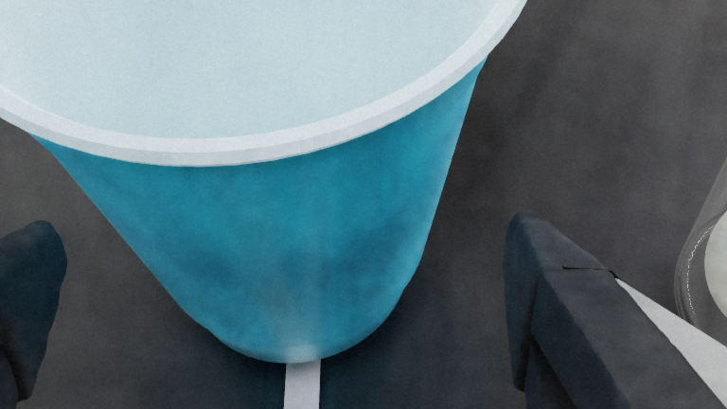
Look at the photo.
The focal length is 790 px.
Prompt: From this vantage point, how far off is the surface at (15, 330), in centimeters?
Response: Estimated at 12.6 cm.

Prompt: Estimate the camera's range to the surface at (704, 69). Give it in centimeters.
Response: Its depth is about 25.4 cm.

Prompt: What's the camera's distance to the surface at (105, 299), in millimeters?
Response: Approximately 213 mm.

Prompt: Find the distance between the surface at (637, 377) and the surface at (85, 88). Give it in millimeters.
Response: Estimated: 117 mm.

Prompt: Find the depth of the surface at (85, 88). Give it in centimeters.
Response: Roughly 15.7 cm.

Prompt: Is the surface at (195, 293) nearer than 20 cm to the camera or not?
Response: yes

